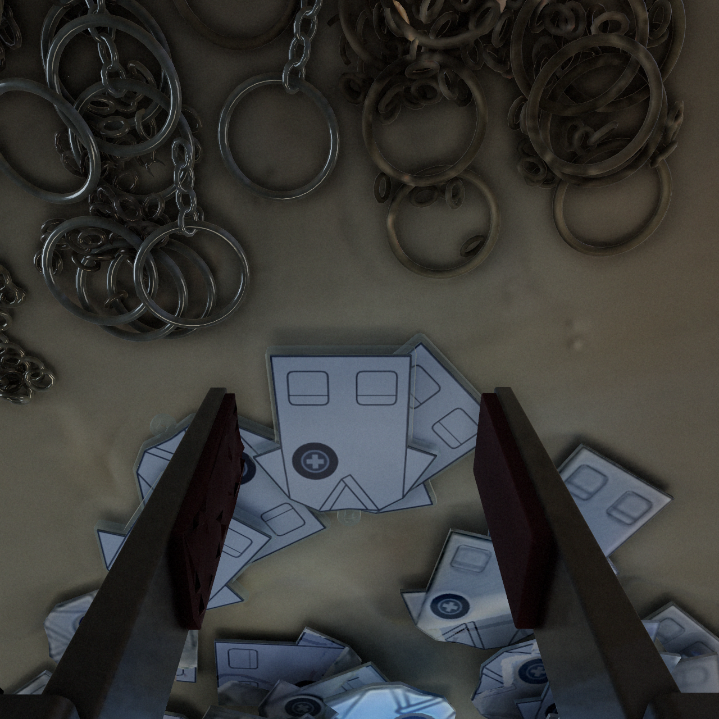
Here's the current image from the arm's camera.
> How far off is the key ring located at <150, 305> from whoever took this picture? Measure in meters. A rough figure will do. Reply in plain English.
The depth of the key ring located at <150, 305> is 0.14 meters.
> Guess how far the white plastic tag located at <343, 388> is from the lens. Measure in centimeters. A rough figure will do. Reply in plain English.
Relative to the camera, the white plastic tag located at <343, 388> sits at a depth of 15 centimeters.
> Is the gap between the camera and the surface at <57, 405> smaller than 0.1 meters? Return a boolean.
False
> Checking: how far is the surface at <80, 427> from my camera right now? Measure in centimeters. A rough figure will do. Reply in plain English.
The z-distance from the camera to the surface at <80, 427> is 16 centimeters.
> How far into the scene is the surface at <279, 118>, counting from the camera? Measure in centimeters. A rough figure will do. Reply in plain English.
Along the camera's viewing axis, the surface at <279, 118> is 13 centimeters out.
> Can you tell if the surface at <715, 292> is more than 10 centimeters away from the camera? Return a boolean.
True
